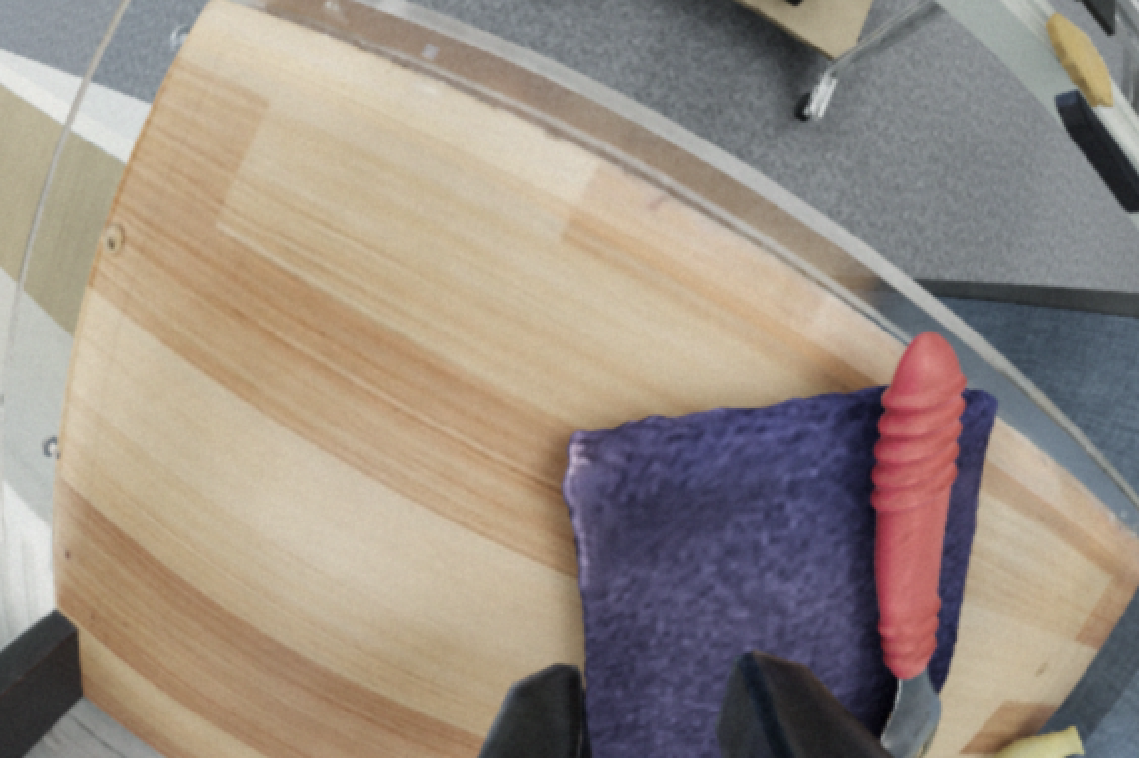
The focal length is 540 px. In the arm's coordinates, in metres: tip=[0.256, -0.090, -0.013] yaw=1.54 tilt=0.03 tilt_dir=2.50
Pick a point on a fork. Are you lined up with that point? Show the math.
Fork: at (908, 477)
Where the gripper would land: (636, 619)
Offset right in the image: about 0.049 m
Offset up in the image: about 0.036 m
Image right, in the arm's axes = (cos(yaw), sin(yaw)) = (cos(1.54), sin(1.54)) = (0.031, 1.000)
Image up, in the arm's axes = (-sin(yaw), cos(yaw)) = (-1.000, 0.031)
Move = offset right * image right + offset up * image up = 0.049 * (0.031, 1.000) + 0.036 * (-1.000, 0.031) = (-0.034, 0.050) m
New position = tip + move = (0.256, -0.090) + (-0.034, 0.050) = (0.222, -0.040) m
Distance to move = sqrt((-0.034)^2 + 0.050^2) = 0.060 m
Lined up (within 0.02 m)? 0.060 >= 0.02, so no
